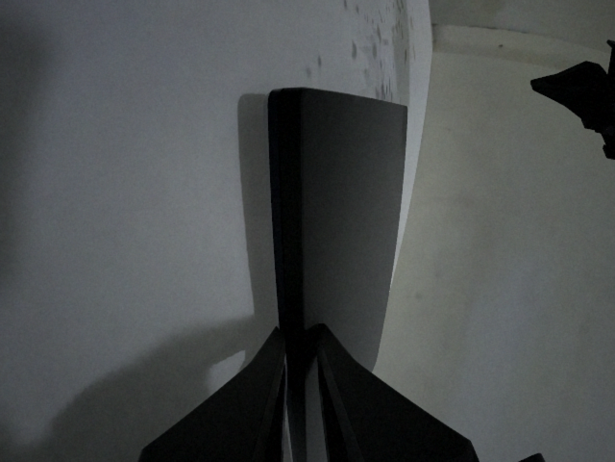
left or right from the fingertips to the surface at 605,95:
Right.
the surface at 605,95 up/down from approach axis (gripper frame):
Up 12.8 centimeters.
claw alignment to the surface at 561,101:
Right 22.9 centimeters / up 11.5 centimeters.
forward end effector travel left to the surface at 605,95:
7.4 centimeters.
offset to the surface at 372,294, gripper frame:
Right 5.2 centimeters / down 4.3 centimeters / forward 8.6 centimeters.
